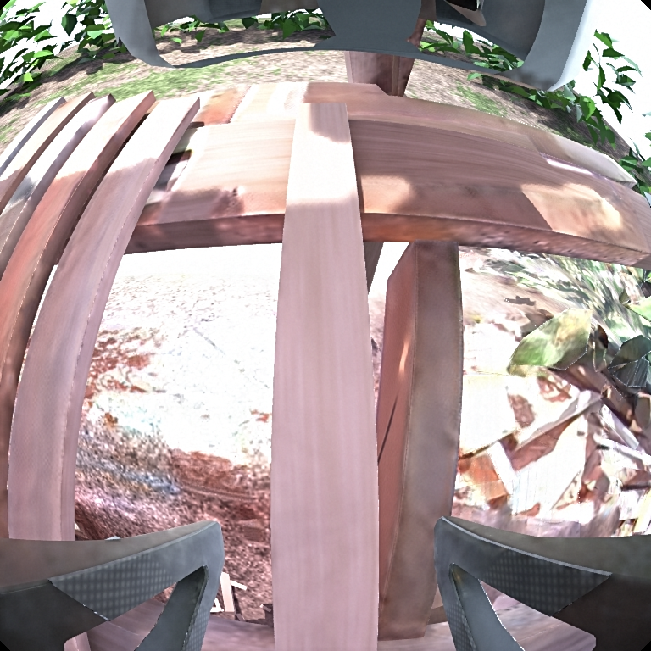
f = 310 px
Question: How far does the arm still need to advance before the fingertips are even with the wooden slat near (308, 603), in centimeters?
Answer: 0.8 cm

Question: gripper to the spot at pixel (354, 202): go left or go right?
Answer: Right

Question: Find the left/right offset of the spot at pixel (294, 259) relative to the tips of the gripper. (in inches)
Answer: Left 0.5 in

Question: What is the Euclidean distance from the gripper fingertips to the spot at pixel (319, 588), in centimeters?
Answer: 3.2 cm

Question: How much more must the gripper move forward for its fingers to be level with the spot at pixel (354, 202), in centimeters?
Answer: 6.6 cm

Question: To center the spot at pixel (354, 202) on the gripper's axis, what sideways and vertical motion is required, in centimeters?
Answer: Right 1.3 cm, up 12.1 cm

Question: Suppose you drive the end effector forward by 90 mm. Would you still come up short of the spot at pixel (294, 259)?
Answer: No

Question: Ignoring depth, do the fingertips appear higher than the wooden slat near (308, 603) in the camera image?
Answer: Yes

